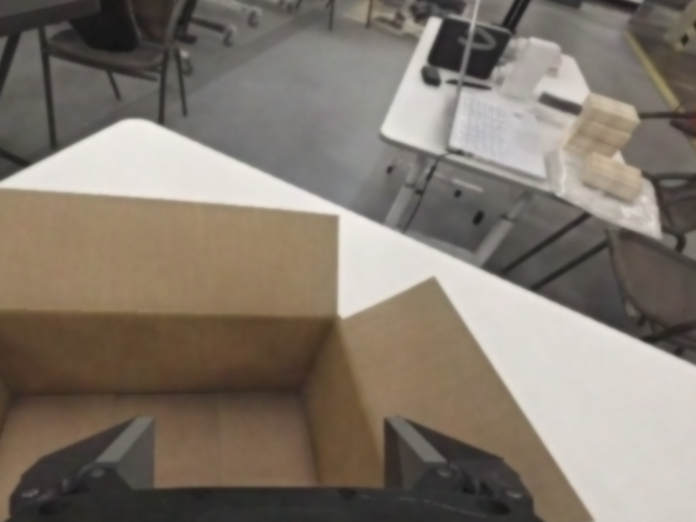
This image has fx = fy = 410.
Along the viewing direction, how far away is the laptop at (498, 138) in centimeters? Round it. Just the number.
108
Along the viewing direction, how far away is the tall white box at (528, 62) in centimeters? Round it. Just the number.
128
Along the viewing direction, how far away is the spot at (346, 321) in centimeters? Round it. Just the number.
26
